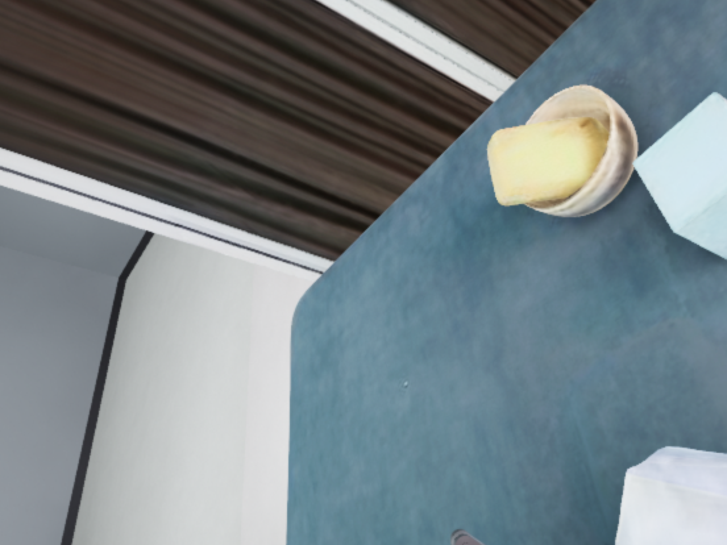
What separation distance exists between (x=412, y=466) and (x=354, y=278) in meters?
0.311

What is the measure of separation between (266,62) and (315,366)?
18.88 inches

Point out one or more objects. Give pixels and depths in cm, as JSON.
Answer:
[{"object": "light blue cube block", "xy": [713, 199], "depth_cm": 38.6}]

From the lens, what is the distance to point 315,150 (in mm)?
1140

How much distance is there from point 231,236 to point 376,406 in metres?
0.643

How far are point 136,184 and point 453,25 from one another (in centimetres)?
64.7

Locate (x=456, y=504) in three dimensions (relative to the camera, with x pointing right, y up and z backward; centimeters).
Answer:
(8.9, -22.0, -60.5)

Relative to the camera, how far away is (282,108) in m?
1.059

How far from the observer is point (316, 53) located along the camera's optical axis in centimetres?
97.7

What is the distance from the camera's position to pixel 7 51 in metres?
0.947

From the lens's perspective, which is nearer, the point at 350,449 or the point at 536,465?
the point at 536,465

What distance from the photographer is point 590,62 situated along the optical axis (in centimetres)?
61.3

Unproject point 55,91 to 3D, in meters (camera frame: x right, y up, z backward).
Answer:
(-0.488, 0.289, -1.008)

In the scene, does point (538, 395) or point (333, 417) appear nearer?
point (538, 395)

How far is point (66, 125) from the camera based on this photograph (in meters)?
1.063

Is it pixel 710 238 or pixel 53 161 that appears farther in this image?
pixel 53 161

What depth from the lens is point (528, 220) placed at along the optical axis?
24.68 inches

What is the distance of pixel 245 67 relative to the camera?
0.991 metres
